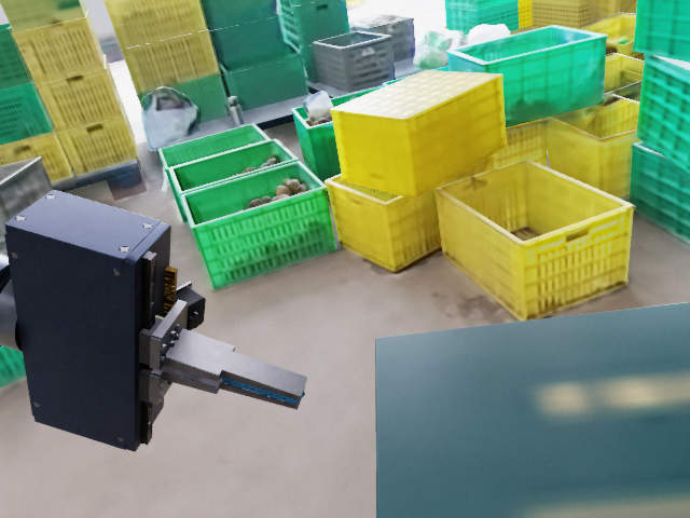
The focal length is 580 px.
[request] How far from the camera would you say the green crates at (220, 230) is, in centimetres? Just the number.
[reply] 195
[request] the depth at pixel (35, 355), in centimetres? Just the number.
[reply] 35
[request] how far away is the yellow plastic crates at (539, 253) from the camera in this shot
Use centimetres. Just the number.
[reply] 148
